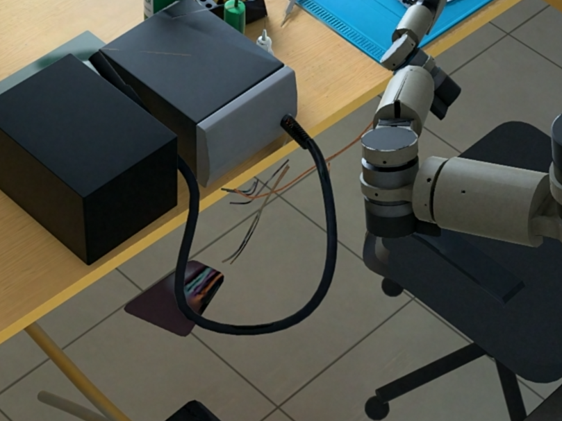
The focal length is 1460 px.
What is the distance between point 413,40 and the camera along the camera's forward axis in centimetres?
220.8

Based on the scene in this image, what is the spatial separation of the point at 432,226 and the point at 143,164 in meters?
0.42

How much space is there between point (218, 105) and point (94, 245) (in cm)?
28.2

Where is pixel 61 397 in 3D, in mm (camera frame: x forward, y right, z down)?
(2850, -430, 366)

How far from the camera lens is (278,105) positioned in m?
2.25

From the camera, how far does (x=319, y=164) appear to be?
87.71 inches

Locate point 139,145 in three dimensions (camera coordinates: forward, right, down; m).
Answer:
(2.095, -0.203, -0.093)

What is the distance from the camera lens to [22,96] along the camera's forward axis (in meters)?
2.15

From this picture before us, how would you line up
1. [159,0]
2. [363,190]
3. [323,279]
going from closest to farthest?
[363,190] → [323,279] → [159,0]

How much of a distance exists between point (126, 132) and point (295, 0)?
55.1 centimetres

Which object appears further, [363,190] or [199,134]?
[199,134]

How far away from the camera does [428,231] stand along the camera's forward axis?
2.01 metres

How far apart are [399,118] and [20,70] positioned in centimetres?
65.7

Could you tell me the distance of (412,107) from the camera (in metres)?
2.03

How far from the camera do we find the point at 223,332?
222.6 centimetres

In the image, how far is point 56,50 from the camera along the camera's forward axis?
237.9 cm

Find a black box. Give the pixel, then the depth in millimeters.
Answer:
(85, 177), 2049 millimeters

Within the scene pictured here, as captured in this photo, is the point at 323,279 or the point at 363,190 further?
the point at 323,279
